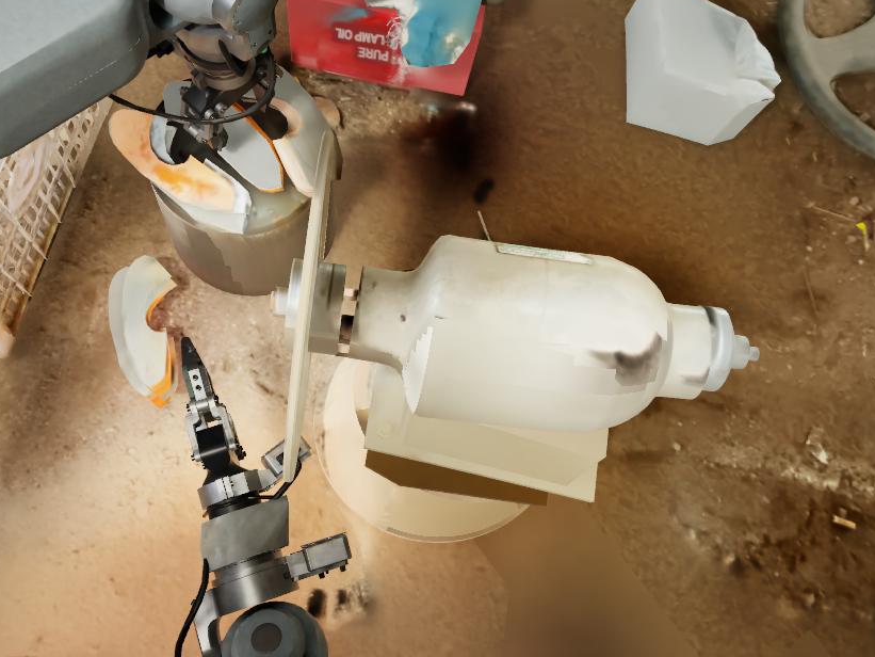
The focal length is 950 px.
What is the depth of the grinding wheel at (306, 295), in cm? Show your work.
Actual span ≈ 25.5 cm
Endpoints: (286, 481), (325, 131)
Span in the image = sqrt((325 - 286)^2 + (481 - 131)^2) = 352 px
Depth = focal length * actual span / span in the image = 950 * 25.5 / 352 = 68.8 cm
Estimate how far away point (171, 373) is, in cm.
112.4
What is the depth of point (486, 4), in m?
1.191
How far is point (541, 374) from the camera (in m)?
0.718
